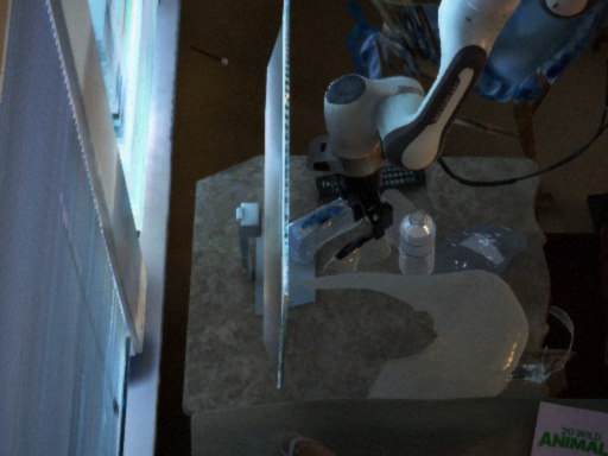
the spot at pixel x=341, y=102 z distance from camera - 3.48 meters.
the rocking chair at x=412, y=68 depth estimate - 4.25 meters.
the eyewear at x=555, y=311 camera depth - 3.99 meters.
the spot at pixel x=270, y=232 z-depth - 3.50 meters.
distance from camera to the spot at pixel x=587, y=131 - 4.60 meters.
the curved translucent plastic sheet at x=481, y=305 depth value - 3.68 meters.
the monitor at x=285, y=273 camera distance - 3.30 meters.
